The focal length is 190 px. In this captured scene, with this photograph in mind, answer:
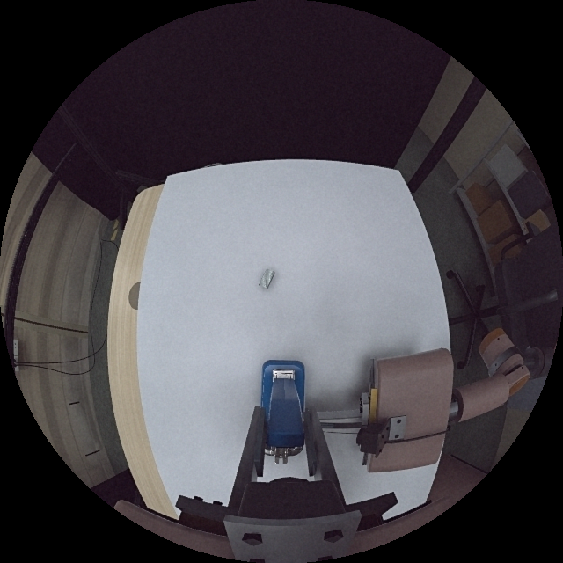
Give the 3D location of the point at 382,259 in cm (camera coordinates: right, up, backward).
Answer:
(15.2, 3.4, -26.6)

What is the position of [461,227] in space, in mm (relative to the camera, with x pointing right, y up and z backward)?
(1487, 447, -1075)

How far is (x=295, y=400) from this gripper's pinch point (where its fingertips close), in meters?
0.02

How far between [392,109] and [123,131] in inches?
62.73

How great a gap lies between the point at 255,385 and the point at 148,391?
0.17 metres

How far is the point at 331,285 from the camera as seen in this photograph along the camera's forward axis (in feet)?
0.83

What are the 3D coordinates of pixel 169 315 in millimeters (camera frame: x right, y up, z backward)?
(-158, -48, -241)

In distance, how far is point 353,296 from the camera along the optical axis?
250 mm

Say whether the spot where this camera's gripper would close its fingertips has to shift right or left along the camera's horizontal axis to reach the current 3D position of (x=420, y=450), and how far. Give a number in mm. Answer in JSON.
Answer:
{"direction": "right", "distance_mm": 142}

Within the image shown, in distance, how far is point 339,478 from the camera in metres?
0.17

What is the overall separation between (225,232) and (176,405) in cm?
26.4

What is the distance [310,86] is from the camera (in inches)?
24.14

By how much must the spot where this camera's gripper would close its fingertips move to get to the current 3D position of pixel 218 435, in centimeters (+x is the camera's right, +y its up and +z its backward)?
(-8.7, -11.6, -8.6)

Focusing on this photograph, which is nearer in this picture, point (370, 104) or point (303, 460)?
point (303, 460)

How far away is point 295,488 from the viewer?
0.03 metres

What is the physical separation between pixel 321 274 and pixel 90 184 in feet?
4.64

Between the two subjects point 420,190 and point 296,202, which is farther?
point 420,190

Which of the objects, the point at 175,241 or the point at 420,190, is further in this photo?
the point at 420,190

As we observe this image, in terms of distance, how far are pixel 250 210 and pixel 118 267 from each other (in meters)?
0.28

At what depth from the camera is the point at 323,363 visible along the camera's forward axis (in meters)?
0.23

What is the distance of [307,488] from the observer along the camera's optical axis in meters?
0.03

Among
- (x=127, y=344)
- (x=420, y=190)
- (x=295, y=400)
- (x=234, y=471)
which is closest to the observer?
(x=295, y=400)

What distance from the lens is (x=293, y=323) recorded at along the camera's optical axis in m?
0.24

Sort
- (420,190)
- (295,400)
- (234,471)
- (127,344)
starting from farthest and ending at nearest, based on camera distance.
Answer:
(420,190) → (127,344) → (234,471) → (295,400)

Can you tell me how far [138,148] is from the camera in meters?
0.79

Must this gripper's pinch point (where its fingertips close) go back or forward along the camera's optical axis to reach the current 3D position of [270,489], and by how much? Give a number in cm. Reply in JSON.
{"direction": "back", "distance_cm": 8.0}

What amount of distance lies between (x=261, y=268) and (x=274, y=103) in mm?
1035
